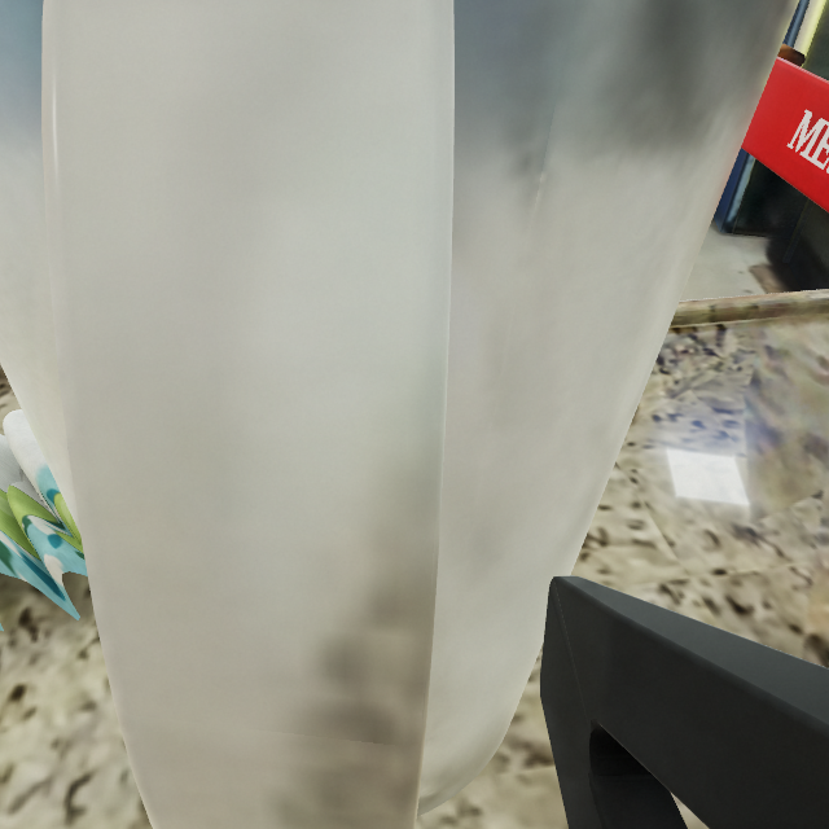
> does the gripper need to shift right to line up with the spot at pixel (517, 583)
Yes.
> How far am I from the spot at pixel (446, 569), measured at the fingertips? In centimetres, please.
Roughly 6.5 centimetres.
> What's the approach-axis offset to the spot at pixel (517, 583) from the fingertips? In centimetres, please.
Something like 6.6 centimetres.
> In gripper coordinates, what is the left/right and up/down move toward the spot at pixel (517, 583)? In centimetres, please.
It's 4.5 centimetres right and 3.6 centimetres down.
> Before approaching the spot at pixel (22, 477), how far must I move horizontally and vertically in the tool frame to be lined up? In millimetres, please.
Move the gripper 129 millimetres left and 80 millimetres down.
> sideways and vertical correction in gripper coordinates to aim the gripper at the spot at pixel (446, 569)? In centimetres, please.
To center the spot at pixel (446, 569) on the tool axis, the gripper moves 2.8 centimetres right and 2.4 centimetres down.
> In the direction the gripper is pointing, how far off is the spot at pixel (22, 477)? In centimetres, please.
22.1 centimetres more.
